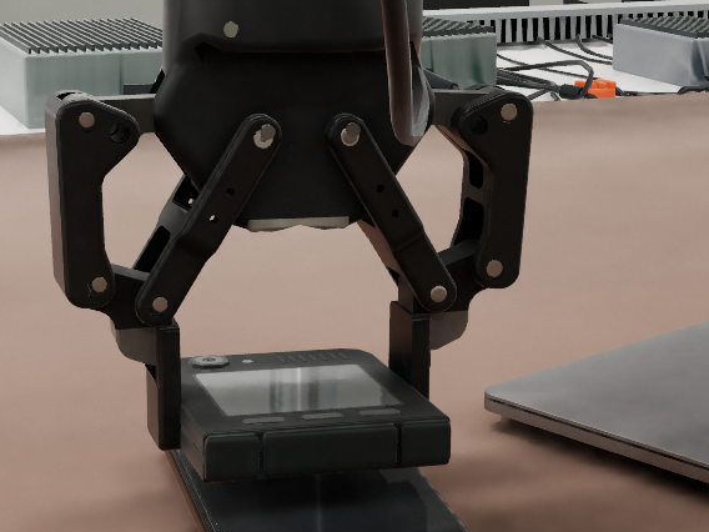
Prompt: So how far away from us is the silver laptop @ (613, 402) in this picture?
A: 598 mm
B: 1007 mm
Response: A

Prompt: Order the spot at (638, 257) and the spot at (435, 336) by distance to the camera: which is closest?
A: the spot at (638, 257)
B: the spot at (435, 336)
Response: B

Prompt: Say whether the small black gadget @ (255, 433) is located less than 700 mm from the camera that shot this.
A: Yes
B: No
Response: A

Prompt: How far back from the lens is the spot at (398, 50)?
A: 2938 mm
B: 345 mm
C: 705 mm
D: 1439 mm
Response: B

